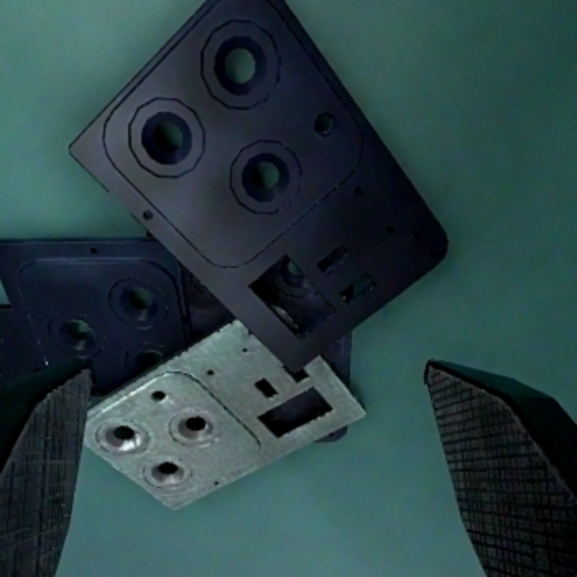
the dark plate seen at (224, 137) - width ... 5.0 centimeters
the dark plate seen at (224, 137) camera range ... 10.8 centimeters
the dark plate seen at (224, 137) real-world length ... 7.4 centimeters
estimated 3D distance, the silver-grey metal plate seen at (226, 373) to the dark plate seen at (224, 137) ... 6.2 centimeters
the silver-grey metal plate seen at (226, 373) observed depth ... 14.5 centimeters
